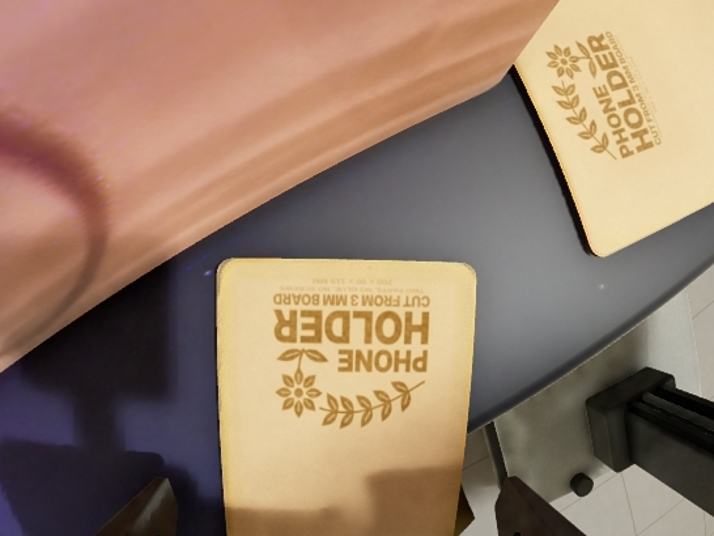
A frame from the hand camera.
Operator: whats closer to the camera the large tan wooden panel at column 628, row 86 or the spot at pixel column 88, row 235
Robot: The closer one is the spot at pixel column 88, row 235.
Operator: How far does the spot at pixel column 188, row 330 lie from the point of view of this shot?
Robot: Around 11.6 cm.
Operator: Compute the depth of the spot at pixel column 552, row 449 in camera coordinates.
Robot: Around 71.5 cm.
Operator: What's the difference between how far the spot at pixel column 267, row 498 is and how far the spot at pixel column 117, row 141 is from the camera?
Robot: Roughly 6.3 cm farther from the camera.
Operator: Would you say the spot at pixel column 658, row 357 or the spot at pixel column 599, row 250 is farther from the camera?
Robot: The spot at pixel column 658, row 357, I'd say.
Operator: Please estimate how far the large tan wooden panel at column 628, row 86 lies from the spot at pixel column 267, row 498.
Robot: Around 16.6 cm, point to point.
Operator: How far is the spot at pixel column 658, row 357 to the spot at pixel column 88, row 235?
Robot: roughly 92.2 cm
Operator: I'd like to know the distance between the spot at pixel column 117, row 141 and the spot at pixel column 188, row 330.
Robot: roughly 7.4 cm
